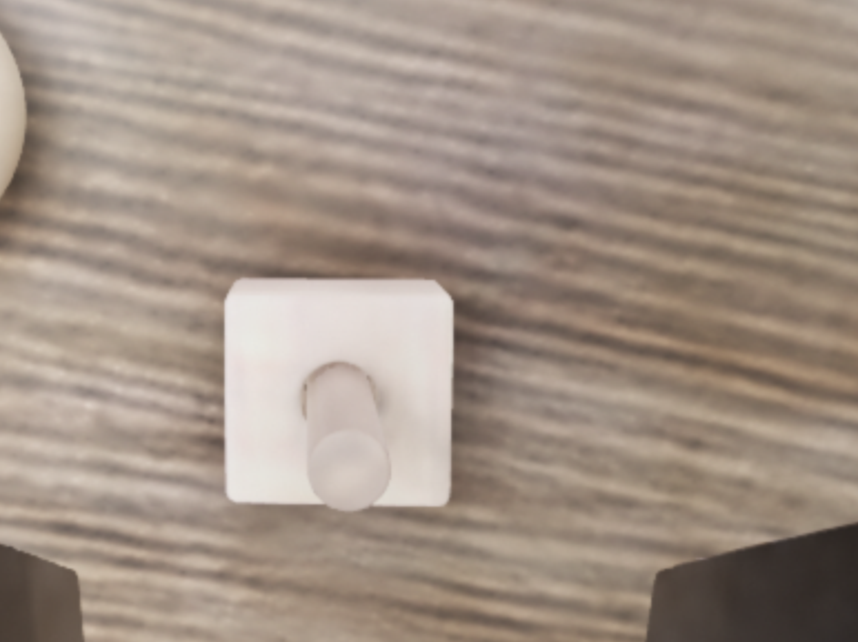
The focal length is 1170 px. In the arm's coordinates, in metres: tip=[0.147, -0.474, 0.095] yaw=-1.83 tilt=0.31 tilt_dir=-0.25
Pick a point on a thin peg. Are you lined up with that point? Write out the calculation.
Thin peg: pixel (338, 400)
Spot straight below the gripper: (343, 441)
Offset right in the image ≈ -0.002 m
Offset up in the image ≈ 0.010 m
Image right, in the arm's axes = (cos(yaw), sin(yaw)) = (cos(-1.83), sin(-1.83)) = (-0.256, -0.967)
Image up, in the arm's axes = (-sin(yaw), cos(yaw)) = (0.967, -0.256)
Move = offset right × image right + offset up × image up = -0.002 × (-0.256, -0.967) + 0.010 × (0.967, -0.256) = (0.010, -0.001) m
Goal = tip + move = (0.147, -0.474) + (0.010, -0.001) = (0.157, -0.475) m
Distance to move = √(0.010² + (-0.001)²) = 0.010 m
Lined up (within 0.02 m)? 0.010 < 0.02, so yes
